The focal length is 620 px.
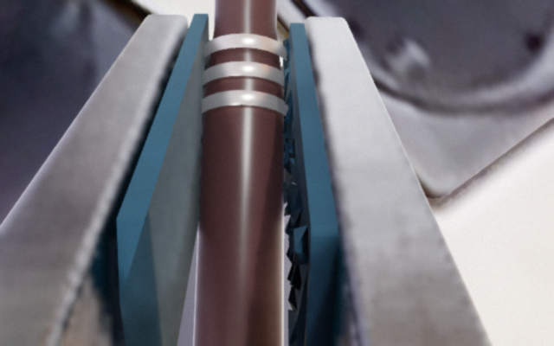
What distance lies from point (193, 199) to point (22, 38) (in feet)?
0.538

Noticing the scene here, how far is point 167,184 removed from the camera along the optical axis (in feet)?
0.175

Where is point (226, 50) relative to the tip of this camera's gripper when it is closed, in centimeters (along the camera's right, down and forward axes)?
(-0.2, -0.2, -1.2)

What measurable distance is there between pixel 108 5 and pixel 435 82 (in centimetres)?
11.2

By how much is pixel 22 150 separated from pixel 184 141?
0.494 ft

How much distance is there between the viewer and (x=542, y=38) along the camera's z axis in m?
0.205

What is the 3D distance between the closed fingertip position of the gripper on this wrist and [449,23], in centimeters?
13.5

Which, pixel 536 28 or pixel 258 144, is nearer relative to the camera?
pixel 258 144

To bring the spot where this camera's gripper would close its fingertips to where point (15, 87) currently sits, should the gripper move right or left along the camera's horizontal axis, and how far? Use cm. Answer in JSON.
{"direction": "left", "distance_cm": 8.1}

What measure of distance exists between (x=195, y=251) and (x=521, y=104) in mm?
112

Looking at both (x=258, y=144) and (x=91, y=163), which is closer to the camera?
(x=91, y=163)

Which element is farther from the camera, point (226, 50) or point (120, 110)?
point (226, 50)

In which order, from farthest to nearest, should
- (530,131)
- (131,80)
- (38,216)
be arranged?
(530,131) → (131,80) → (38,216)

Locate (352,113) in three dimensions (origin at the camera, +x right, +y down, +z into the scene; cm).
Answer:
(0.7, -0.6, 6.0)

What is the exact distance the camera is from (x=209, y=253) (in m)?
0.074

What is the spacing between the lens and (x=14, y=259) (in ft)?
0.131

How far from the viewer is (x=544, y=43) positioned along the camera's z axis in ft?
0.672

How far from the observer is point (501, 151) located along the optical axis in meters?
0.192

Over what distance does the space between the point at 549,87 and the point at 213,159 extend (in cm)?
15.5

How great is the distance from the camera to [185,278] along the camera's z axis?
6.6cm

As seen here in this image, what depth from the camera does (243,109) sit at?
0.078 metres

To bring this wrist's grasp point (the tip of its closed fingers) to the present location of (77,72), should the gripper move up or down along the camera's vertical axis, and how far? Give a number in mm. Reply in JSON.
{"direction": "up", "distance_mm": 19}

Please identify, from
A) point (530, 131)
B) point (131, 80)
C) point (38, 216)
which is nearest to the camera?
point (38, 216)

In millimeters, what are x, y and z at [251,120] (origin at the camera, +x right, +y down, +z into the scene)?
(-3, -7, 78)

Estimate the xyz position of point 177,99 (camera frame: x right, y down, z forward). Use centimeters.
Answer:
(-1.0, -0.7, 6.2)

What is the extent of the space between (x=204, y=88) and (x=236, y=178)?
0.051 ft

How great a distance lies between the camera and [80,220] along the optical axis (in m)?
0.044
